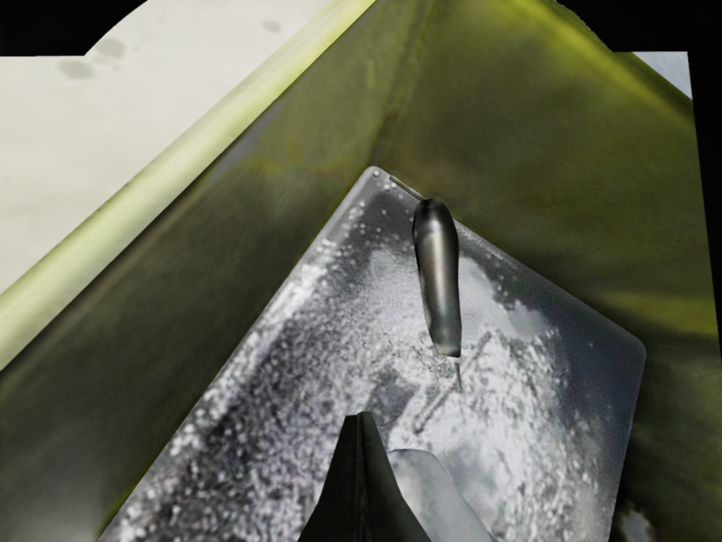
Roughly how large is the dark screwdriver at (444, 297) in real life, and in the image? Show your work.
Real span ≈ 13.1 cm
Edges: (429, 199), (453, 356)
Span in pixels = √((453 - 429)² + (356 - 199)²) = 159 px
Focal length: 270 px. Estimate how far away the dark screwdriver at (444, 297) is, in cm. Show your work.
Depth = focal length · real span / span in pixels = 270 · 13.1 / 159 = 22.2 cm
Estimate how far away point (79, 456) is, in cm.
8.5
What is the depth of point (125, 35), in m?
0.238
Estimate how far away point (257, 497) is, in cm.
16.5
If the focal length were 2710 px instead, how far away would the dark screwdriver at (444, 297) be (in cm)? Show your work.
Depth = focal length · real span / span in pixels = 2710 · 13.1 / 159 = 223.3 cm
